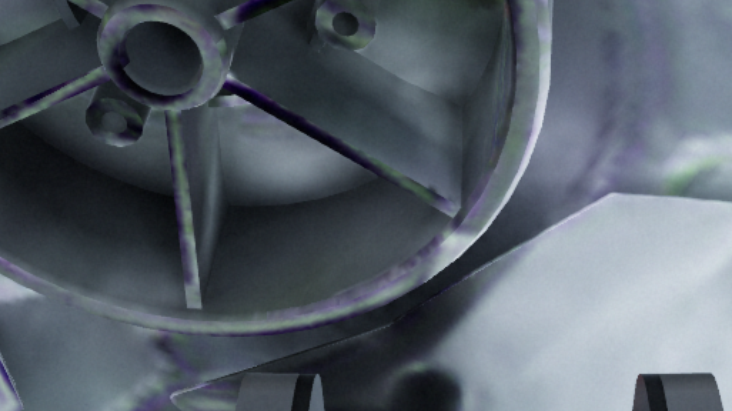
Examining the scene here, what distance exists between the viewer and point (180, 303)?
0.201 m

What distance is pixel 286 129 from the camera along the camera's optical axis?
0.673 feet

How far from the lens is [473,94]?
19.9 centimetres

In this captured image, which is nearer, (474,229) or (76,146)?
(474,229)

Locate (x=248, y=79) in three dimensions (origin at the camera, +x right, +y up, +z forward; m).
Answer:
(-0.016, 0.018, 0.175)

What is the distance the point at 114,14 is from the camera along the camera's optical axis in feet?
0.545

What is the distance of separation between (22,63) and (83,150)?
2.7 cm

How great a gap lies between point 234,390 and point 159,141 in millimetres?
47

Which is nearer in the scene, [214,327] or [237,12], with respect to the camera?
[237,12]

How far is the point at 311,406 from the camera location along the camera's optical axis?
11.3 centimetres

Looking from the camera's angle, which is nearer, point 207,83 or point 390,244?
point 207,83

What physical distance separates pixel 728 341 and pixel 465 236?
53 millimetres

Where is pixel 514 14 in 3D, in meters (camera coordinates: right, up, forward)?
(0.020, 0.025, 0.161)

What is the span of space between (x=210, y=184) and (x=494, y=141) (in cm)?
5.1

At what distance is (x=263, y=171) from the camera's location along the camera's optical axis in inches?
8.33

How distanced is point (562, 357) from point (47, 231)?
3.42 inches

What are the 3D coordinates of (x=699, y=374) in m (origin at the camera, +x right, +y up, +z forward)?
(0.031, -0.016, 0.113)

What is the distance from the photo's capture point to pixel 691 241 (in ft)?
0.654

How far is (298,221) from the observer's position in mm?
213

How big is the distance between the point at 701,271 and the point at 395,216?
5.1 cm

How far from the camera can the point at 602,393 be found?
0.206 meters
